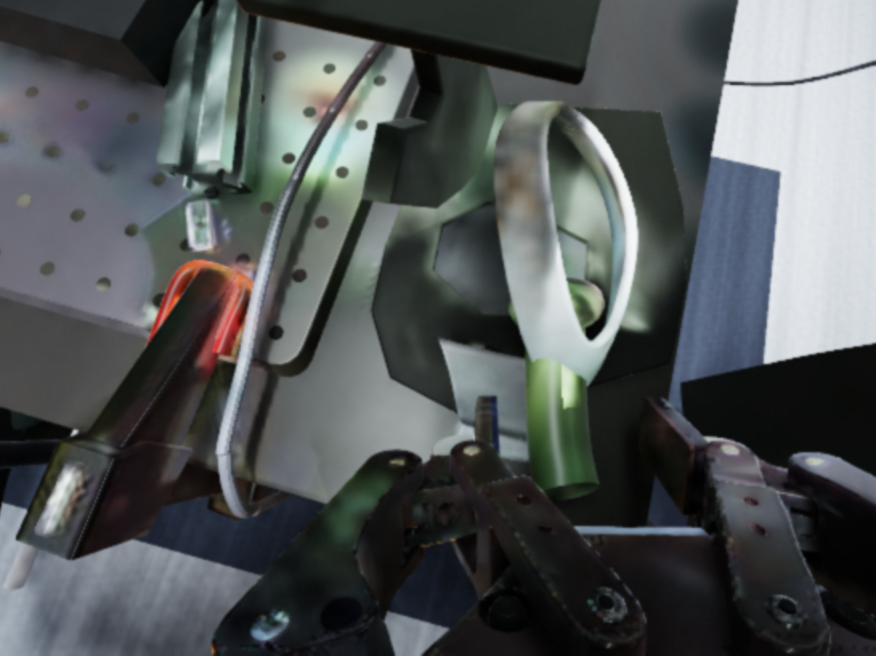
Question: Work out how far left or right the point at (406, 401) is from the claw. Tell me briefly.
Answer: Estimate: 62 mm left.

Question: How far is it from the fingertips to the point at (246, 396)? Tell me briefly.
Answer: That's about 131 mm.

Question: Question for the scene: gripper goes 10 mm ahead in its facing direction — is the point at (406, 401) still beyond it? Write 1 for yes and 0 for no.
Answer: 1

